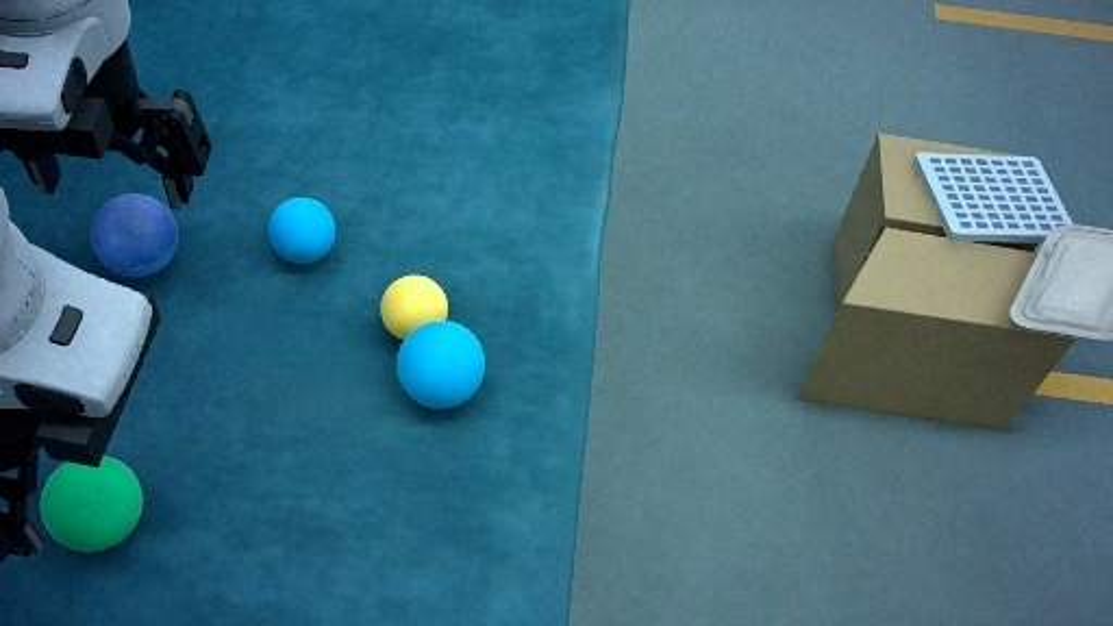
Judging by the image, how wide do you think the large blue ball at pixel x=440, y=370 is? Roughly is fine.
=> 6 cm
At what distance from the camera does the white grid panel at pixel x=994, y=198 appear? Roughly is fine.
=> 165 cm
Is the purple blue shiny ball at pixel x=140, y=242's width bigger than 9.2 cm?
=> no
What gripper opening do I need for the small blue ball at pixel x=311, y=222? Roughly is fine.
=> 5 cm
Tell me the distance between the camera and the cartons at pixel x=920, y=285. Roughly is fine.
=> 158 cm
